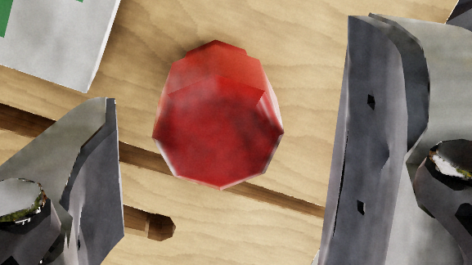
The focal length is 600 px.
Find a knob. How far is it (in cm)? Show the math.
Position in the image: (223, 136)
Edges: (160, 96), (282, 136)
Size in the image = √((282 - 160)² + (136 - 96)²) = 128 px
True size ≈ 2.4 cm
Distance = focal length × true size / size in the image = 600 × 2.4 / 128 = 11.2 cm
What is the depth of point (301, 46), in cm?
13.3
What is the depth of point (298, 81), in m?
0.137
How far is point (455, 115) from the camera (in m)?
0.067
